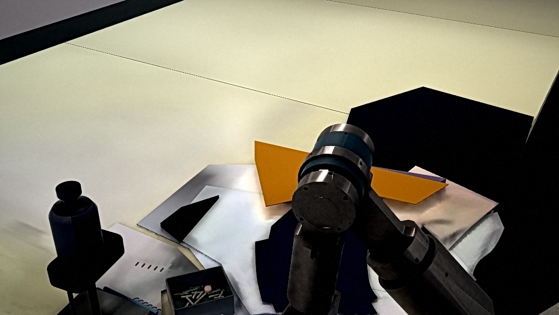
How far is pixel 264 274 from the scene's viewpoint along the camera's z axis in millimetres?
1162

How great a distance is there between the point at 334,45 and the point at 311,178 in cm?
199.8

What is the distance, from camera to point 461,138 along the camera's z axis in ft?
5.586

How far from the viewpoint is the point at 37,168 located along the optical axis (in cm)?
154.6

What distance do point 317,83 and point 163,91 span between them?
1.782ft

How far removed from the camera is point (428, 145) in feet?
5.457

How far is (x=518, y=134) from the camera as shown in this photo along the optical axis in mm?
1730

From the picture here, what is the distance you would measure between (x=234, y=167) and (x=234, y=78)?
63.5 centimetres

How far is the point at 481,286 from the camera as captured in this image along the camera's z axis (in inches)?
93.53

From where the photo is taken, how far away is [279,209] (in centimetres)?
137.4

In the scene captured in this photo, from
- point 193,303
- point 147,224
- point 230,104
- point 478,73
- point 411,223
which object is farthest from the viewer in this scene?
point 478,73

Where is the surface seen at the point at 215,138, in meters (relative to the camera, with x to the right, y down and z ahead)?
(-0.189, -0.055, 1.702)

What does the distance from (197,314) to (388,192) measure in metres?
0.555

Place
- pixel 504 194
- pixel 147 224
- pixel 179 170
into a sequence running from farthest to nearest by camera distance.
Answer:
pixel 179 170 → pixel 504 194 → pixel 147 224

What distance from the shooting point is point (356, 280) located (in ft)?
3.780

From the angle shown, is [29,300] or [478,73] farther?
[478,73]

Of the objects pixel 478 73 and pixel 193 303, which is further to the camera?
pixel 478 73

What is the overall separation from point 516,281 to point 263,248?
1581 millimetres

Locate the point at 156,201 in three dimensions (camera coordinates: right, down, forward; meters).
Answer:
(-0.301, 0.108, 1.418)

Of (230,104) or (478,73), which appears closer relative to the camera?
(230,104)

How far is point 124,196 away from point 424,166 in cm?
79.1

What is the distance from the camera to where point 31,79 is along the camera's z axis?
81.79 inches

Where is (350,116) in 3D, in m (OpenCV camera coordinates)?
(0.223, -0.130, 1.826)
